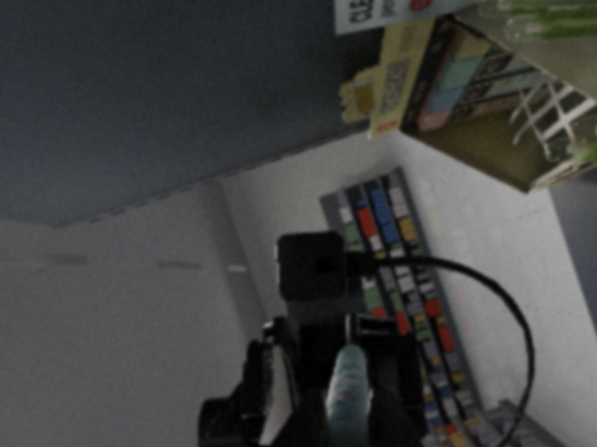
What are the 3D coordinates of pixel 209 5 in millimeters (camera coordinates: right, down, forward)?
(-39, -100, 251)

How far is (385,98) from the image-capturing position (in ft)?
1.287

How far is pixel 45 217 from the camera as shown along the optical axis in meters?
0.511

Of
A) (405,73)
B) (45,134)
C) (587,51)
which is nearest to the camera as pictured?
(587,51)

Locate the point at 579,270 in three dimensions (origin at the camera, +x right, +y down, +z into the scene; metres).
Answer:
(0.291, 0.048, 0.496)

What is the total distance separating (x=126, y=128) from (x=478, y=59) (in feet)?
0.784

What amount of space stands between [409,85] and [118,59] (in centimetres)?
20.4

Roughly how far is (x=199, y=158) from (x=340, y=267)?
0.223 m

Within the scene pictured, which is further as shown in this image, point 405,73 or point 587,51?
point 405,73

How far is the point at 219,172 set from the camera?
548 mm

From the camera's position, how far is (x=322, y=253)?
312mm

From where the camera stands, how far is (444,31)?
30.8 cm

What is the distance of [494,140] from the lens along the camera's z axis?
0.477 m

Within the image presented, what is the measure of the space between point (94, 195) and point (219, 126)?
15.4 centimetres

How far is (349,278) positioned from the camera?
325 mm

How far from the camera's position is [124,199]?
1.756 ft

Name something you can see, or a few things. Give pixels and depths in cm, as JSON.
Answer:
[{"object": "box", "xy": [482, 108], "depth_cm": 45.3}, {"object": "green pencil", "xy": [515, 27], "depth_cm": 19.9}]

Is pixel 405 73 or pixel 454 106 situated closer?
pixel 405 73
